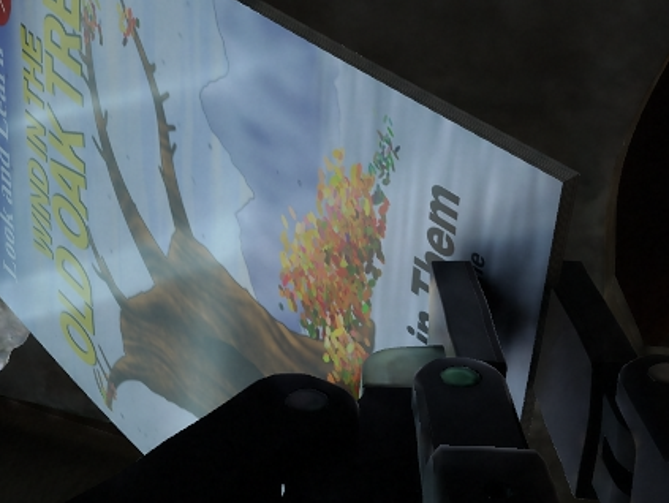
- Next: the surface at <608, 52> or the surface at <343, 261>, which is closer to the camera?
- Looks like the surface at <343, 261>.
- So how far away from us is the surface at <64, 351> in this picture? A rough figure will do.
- Somewhere near 32 centimetres.
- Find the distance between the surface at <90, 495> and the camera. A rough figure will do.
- Depth: 10 centimetres.
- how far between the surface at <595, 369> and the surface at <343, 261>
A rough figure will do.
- 7 centimetres or so.
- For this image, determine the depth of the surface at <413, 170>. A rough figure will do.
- 17 centimetres from the camera.
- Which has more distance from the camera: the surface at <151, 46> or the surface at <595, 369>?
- The surface at <151, 46> is the farther one.
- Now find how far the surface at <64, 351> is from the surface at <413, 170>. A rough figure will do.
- roughly 18 centimetres
